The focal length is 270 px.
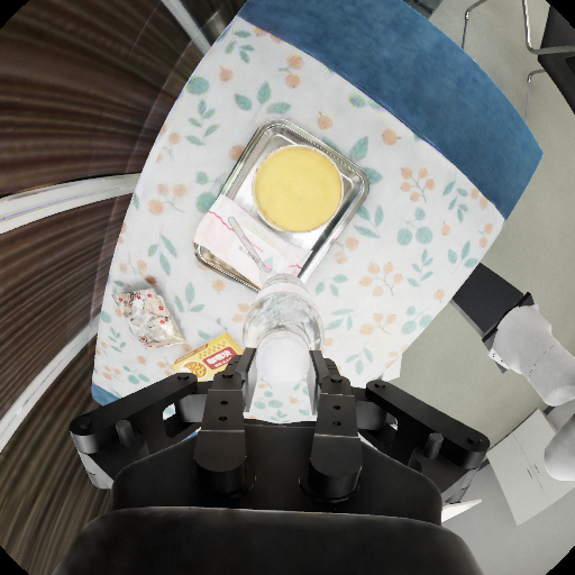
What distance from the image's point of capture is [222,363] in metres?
0.492

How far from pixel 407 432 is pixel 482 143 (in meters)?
0.483

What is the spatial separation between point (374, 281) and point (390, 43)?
40.1cm

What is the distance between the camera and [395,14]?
0.231m

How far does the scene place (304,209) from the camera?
0.339 meters

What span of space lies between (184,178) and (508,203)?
0.576 metres

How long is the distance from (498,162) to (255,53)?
1.445 ft

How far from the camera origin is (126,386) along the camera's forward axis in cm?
56.9

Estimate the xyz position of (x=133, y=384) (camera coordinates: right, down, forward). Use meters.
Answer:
(-0.392, 0.246, 0.566)

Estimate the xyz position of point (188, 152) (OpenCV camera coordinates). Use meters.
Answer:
(-0.148, -0.201, 0.342)

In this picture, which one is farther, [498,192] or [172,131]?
[498,192]

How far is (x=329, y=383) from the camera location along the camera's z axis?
0.105m

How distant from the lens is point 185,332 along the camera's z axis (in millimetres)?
489

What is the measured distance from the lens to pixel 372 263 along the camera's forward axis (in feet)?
1.393

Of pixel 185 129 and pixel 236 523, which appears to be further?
pixel 185 129

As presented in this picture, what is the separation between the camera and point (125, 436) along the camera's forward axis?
6.2 centimetres

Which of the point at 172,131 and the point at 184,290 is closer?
the point at 172,131
